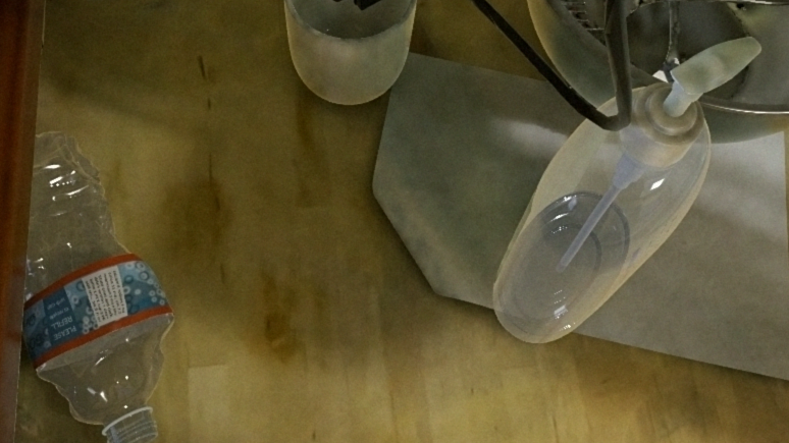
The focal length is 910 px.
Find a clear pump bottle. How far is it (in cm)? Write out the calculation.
Pixel: (586, 240)
Edge pixels: (542, 177), (649, 257)
Size in pixels = sqrt((649 - 542)^2 + (257 - 177)^2) = 134 px
True size: about 6.1 cm
Depth = focal length * true size / size in pixels = 910 * 6.1 / 134 = 41.4 cm
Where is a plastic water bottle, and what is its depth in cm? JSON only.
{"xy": [85, 350], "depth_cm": 50.0}
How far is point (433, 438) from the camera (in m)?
0.532
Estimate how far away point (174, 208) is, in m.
0.592
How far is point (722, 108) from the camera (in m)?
0.486
